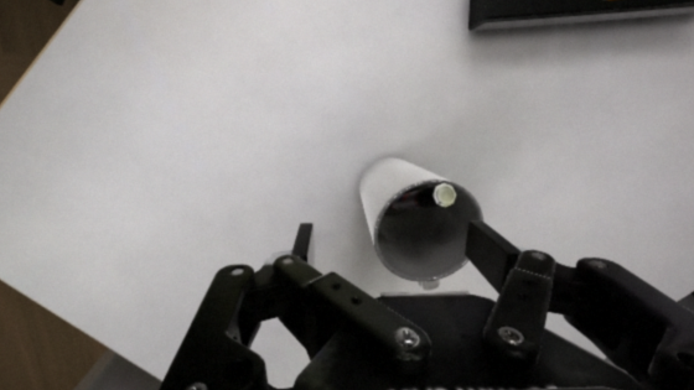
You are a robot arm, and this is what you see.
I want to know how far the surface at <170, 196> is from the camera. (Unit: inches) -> Approximately 12.4 inches.
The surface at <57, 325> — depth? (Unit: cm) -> Approximately 115.3 centimetres.
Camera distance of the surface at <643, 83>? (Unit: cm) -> Approximately 33.3 centimetres.
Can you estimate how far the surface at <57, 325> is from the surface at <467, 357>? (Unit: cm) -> Approximately 174.2 centimetres.
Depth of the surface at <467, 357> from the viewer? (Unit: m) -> Approximately 0.074 metres.
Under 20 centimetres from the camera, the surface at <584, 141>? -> No.
